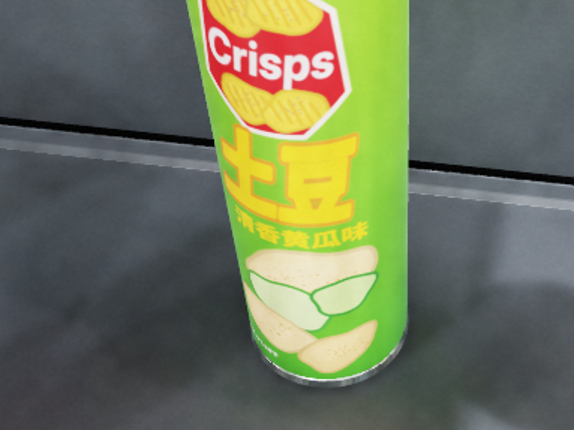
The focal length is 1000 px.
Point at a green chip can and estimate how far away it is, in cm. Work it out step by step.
Position in the image: (342, 167)
Endpoints: (218, 165), (407, 155)
Size in the image = √((407 − 218)² + (165 − 155)²) = 189 px
Physical size ≈ 6.4 cm
Distance = focal length × physical size / size in the image = 1000 × 6.4 / 189 = 33.9 cm
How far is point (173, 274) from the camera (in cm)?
45.2
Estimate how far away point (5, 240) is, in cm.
46.5
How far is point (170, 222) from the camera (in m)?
0.47
